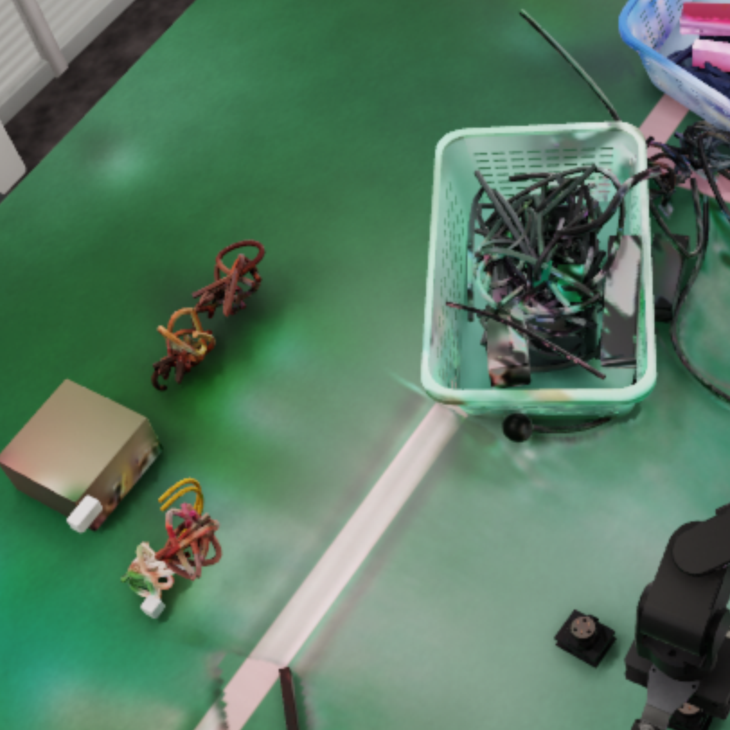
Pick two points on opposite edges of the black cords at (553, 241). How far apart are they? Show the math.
Physical size ≈ 25.8 cm
Opposite edges: (537, 372), (562, 170)
Apparent size = √((562 - 537)² + (372 - 170)²) = 204 px
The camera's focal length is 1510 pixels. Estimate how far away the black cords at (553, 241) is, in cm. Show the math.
Depth = focal length · physical size / apparent size = 1510 · 25.8 / 204 = 191.0 cm
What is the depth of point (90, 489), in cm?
181.3
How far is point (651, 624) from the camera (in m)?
1.34
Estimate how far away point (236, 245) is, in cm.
197.9
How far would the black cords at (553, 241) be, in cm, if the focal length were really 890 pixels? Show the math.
Depth = focal length · physical size / apparent size = 890 · 25.8 / 204 = 112.6 cm
